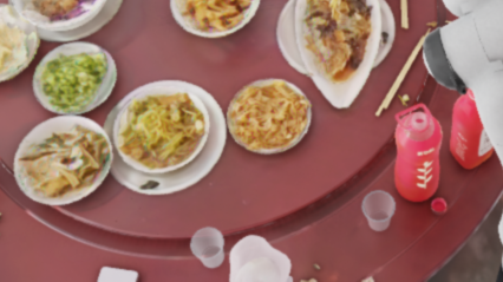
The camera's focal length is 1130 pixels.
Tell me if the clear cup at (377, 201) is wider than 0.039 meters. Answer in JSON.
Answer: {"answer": true}
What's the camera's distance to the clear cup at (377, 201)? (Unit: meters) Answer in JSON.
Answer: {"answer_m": 2.34}
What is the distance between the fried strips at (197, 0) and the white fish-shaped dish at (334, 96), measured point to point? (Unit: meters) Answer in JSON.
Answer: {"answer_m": 0.38}
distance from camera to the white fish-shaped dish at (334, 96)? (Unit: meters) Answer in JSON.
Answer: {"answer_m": 2.45}
